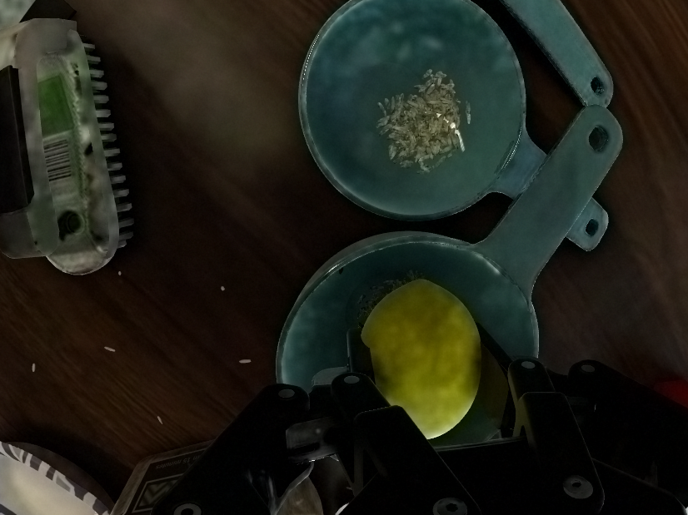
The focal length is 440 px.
> State whether the patterned paper bowl at (41, 487) appears left or right of the gripper.
left
> Would moving the gripper 4 centimetres in its pointing direction leave it still before the teal scoop at (411, 141)? Return a boolean.
false
> Find the depth of the patterned paper bowl at (41, 487). (in cm) Round it. Write numbers in words.
twenty-three centimetres
